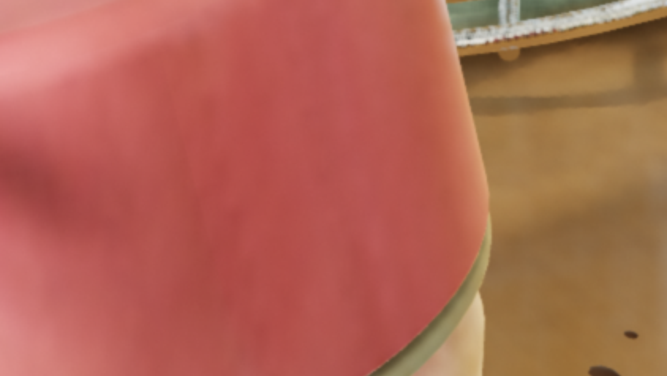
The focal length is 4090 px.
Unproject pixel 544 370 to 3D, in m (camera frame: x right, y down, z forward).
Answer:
(0.023, 0.020, 0.449)

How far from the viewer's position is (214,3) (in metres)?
0.245

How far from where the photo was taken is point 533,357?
45.1cm

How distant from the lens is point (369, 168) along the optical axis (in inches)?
10.08

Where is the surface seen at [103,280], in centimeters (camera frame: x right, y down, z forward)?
(-1.4, 0.6, 24.9)

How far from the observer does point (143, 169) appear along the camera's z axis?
0.807ft

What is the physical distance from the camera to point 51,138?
0.800 feet

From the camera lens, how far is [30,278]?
0.248 meters

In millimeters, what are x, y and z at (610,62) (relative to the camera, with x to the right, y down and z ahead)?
(34, -16, 506)

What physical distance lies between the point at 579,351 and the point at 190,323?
20.2 centimetres

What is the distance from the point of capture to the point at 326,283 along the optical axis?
0.838 ft

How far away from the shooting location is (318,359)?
25.7 centimetres

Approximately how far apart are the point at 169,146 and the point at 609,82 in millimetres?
259

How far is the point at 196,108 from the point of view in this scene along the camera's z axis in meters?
0.246
